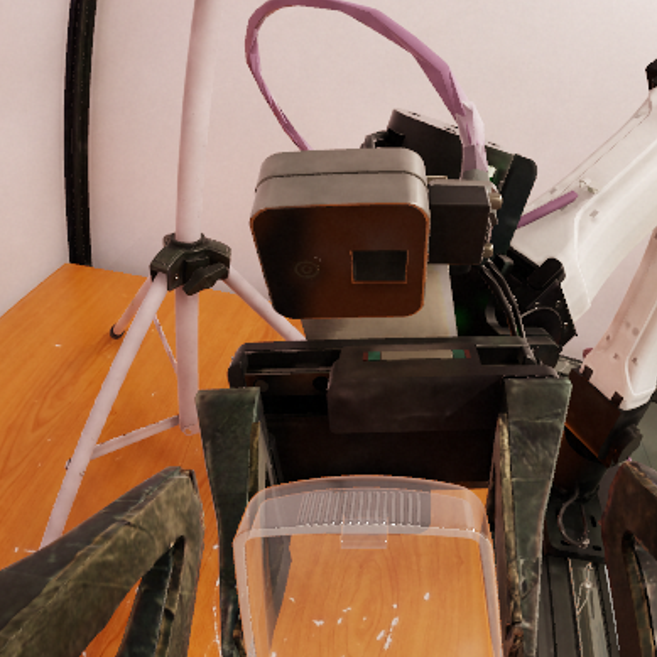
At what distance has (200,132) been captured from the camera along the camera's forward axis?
328 millimetres

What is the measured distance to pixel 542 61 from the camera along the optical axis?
589 millimetres

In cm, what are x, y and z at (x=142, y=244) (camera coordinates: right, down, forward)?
(-31.1, -14.7, 84.4)

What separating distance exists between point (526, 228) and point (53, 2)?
722 millimetres

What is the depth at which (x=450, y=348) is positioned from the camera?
162mm

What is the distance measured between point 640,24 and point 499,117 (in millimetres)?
241

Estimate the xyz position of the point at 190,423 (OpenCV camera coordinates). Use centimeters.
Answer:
(-12.7, 8.4, 46.5)

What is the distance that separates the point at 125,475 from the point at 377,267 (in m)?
0.425

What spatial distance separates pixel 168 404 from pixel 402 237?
0.503 meters

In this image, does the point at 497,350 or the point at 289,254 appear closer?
the point at 289,254

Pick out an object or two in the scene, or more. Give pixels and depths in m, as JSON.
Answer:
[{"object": "clear metronome cover", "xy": [390, 639], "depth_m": 0.108}]

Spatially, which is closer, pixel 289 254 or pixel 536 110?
pixel 289 254

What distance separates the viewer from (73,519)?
1.387ft

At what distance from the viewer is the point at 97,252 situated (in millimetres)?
869

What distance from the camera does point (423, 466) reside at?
0.567 feet

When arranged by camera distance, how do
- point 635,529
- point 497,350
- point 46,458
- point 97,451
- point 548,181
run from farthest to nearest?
point 548,181
point 46,458
point 97,451
point 497,350
point 635,529

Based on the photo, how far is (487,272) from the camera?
0.221m

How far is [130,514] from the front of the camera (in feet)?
0.240
